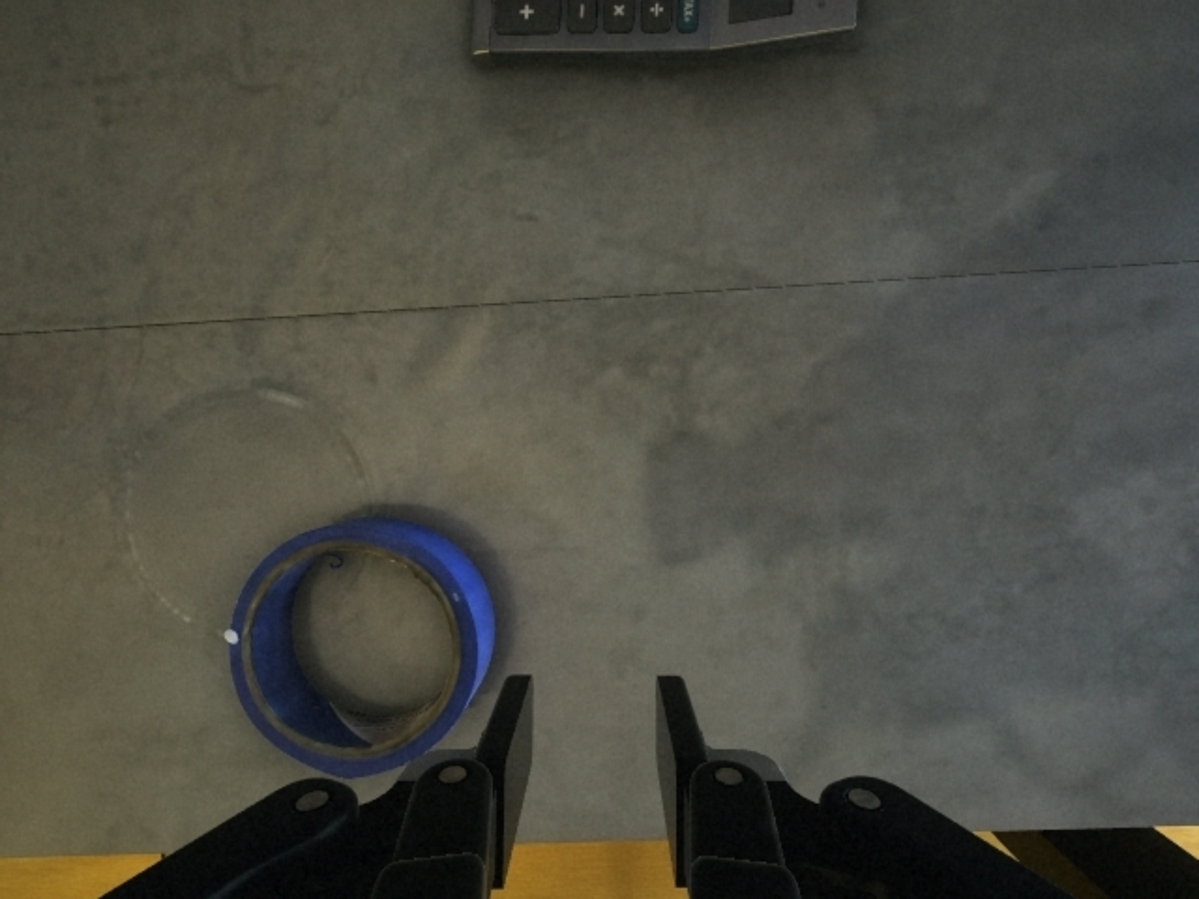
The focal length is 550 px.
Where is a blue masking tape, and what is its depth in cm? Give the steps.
Pixel: (266, 682)
Endpoints: (288, 756), (425, 528)
Span in pixels = √((425 - 288)² + (756 - 528)²) = 266 px
True span ≈ 9.7 cm
Distance from the camera = focal length × true span / span in pixels = 550 × 9.7 / 266 = 20.1 cm
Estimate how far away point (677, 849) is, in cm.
9.2
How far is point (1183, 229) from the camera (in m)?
0.211
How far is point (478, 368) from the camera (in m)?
0.222
